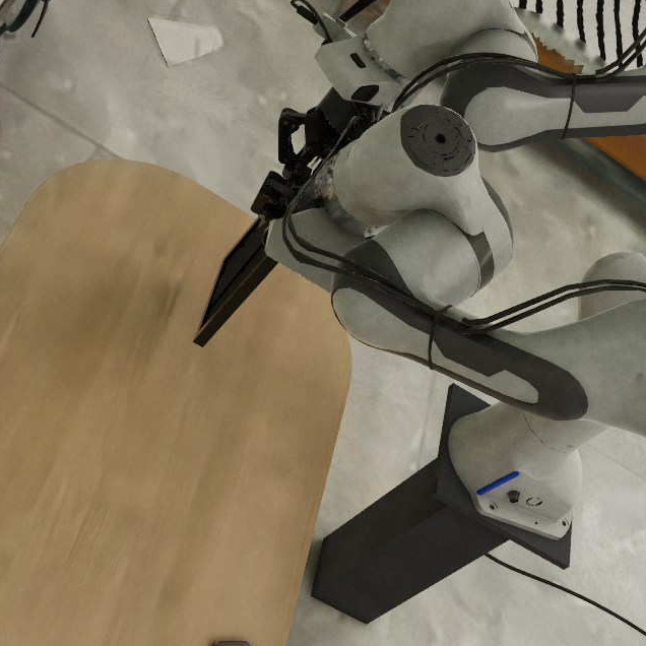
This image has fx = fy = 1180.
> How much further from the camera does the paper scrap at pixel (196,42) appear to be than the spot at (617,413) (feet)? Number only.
5.2
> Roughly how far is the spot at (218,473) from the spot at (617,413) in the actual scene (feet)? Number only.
2.0
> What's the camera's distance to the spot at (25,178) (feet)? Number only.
6.8
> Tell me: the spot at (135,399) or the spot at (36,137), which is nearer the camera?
spot at (135,399)
